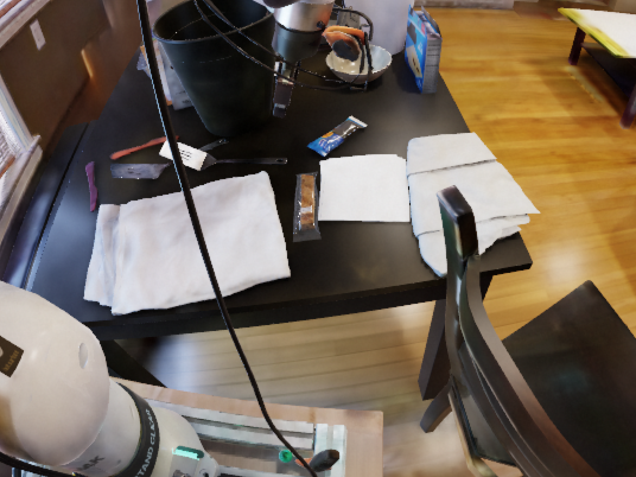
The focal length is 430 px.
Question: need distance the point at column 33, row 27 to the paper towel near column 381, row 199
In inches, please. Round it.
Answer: It's about 66 in.

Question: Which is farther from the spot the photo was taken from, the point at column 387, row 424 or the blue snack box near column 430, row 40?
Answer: It would be the point at column 387, row 424.

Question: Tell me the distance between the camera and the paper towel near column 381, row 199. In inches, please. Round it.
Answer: Maybe 31 in.

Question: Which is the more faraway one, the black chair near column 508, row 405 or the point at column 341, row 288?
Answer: I think the point at column 341, row 288.

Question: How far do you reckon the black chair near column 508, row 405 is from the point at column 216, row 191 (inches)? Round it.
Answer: It comes to 25 in.

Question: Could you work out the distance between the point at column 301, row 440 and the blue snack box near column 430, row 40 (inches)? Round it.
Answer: Close to 33 in.

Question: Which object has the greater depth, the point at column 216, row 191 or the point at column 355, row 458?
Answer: That's the point at column 216, row 191.

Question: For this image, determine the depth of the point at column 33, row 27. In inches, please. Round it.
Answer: About 56 in.

